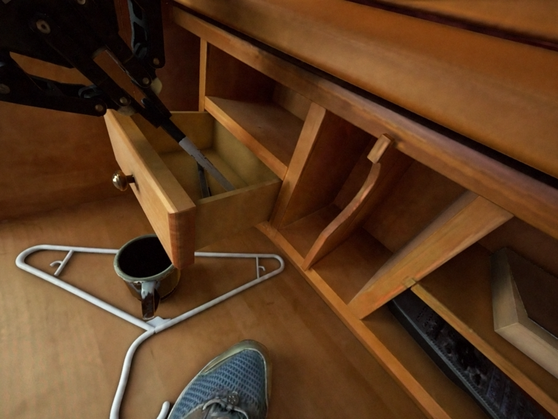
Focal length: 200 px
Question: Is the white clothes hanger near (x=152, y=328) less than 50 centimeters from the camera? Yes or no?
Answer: Yes.

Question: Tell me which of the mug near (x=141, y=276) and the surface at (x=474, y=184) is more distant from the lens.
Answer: mug near (x=141, y=276)

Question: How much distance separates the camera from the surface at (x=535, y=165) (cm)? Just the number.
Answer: 6.4

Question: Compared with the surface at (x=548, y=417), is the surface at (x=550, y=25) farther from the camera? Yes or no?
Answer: No.

